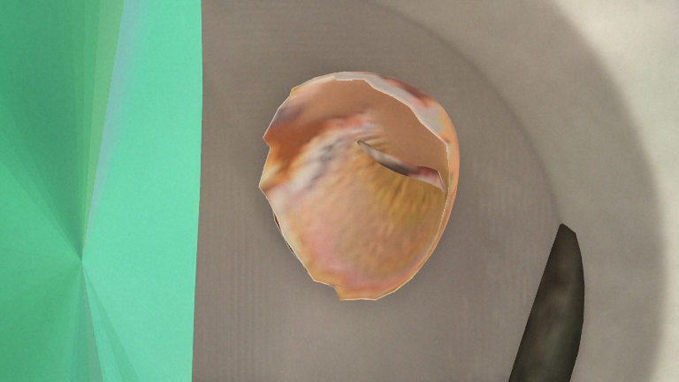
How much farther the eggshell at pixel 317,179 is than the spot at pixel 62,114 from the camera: 13 centimetres.
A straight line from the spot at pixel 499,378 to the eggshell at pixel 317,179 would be 6 centimetres long.
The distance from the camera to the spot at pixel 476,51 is 28 centimetres.
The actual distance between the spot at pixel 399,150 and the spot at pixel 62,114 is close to 14 centimetres.
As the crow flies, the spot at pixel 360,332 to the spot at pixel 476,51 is 7 centimetres.
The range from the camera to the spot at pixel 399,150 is 28 centimetres.
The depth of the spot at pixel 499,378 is 29 centimetres.
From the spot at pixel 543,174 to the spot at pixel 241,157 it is 7 centimetres.
